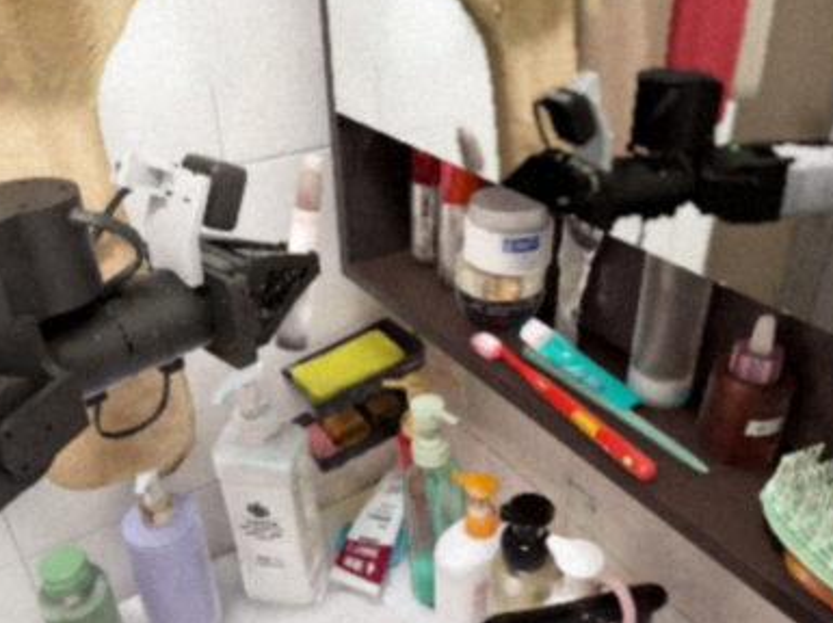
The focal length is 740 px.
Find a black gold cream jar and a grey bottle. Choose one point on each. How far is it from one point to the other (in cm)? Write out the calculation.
Black gold cream jar: pixel (483, 312), depth ≈ 58.3 cm
Grey bottle: pixel (667, 386), depth ≈ 50.1 cm
Offset across the image ≈ 13.2 cm
Depth offset = 58.3 - 50.1 = 8.2 cm
Straight-line distance = √(offset across the image² + depth offset²) = √(13.2² + 8.2²) = 15.5 cm
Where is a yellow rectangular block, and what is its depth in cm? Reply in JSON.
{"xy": [364, 364], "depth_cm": 75.4}
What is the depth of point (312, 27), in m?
0.645
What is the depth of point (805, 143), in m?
0.302
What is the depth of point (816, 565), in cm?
37.0
